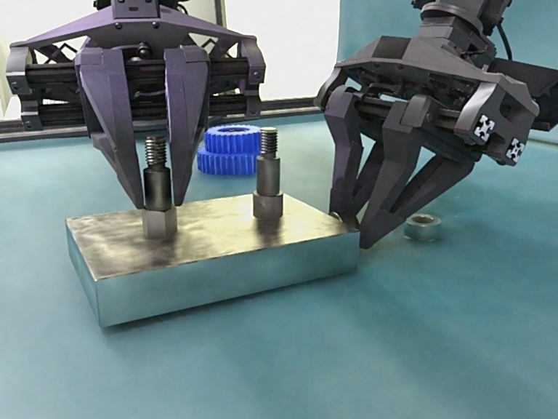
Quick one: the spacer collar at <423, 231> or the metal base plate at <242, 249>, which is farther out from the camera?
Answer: spacer collar
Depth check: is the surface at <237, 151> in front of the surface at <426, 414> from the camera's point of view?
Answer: no
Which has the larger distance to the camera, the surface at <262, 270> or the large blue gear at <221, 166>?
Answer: large blue gear at <221, 166>
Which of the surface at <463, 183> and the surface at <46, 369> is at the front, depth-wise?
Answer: surface at <46, 369>
